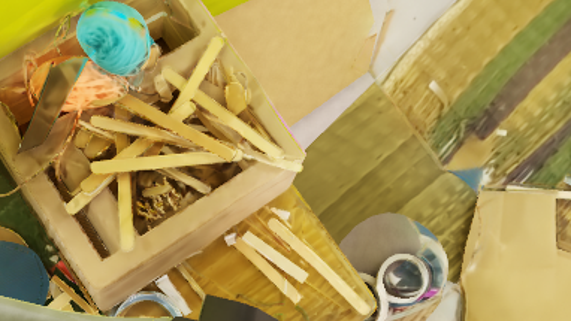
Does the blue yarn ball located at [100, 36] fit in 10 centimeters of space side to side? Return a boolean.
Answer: True
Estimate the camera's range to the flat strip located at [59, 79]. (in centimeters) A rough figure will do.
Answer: 79
